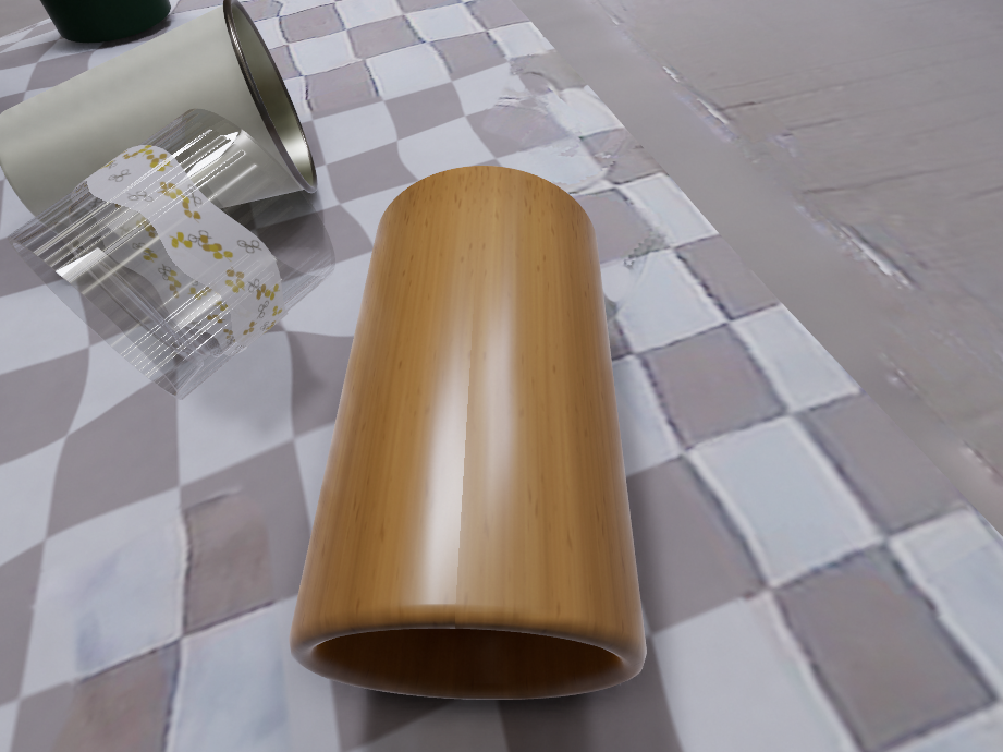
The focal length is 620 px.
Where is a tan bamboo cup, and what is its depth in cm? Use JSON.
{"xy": [500, 516], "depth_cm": 11.0}
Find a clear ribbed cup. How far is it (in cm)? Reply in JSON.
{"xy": [144, 280], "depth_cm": 17.2}
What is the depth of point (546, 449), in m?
0.121
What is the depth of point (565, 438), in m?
0.125
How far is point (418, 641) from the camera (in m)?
0.153
